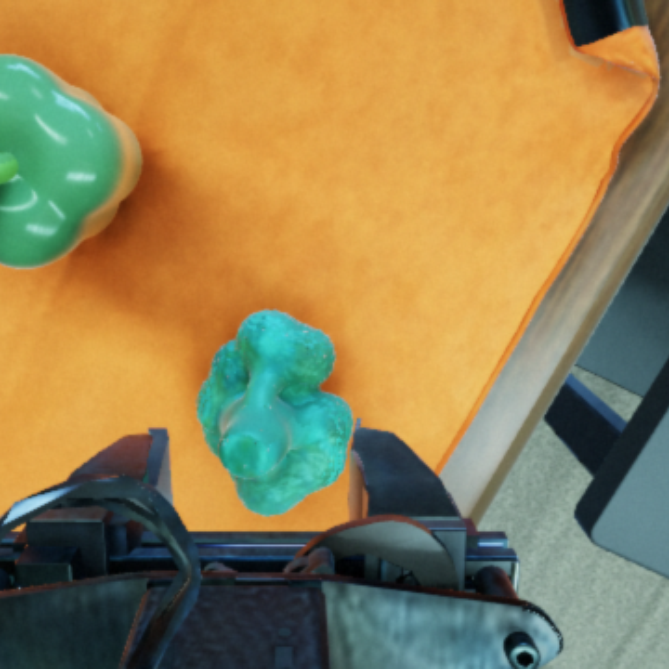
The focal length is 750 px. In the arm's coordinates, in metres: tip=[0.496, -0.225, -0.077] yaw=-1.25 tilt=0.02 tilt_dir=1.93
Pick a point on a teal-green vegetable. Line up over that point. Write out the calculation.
Teal-green vegetable: pixel (253, 430)
Where the gripper would land: (258, 457)
Offset right in the image ≈ -0.001 m
Offset up in the image ≈ 0.007 m
Image right, in the arm's axes = (cos(yaw), sin(yaw)) = (cos(-1.25), sin(-1.25)) = (0.315, -0.949)
Image up, in the arm's axes = (-sin(yaw), cos(yaw)) = (0.949, 0.315)
Move = offset right × image right + offset up × image up = -0.001 × (0.315, -0.949) + 0.007 × (0.949, 0.315) = (0.006, 0.003) m
New position = tip + move = (0.496, -0.225) + (0.006, 0.003) = (0.502, -0.222) m
Length of the move = √(0.006² + 0.003²) = 0.007 m
Lined up already (within 0.02 m)? 0.007 < 0.02, so yes
